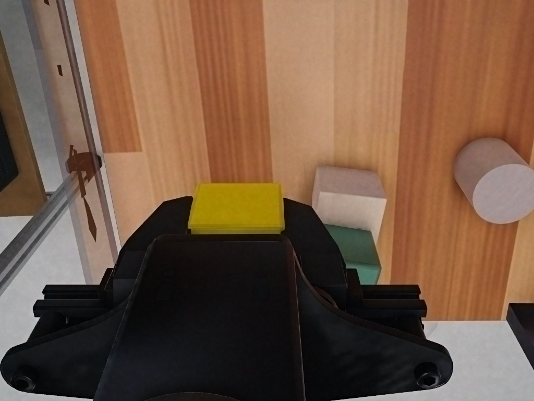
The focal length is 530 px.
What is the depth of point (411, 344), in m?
0.12
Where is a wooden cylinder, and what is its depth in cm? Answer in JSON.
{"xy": [493, 172], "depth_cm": 21.7}
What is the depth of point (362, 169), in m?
0.25
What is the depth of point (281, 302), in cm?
8.7
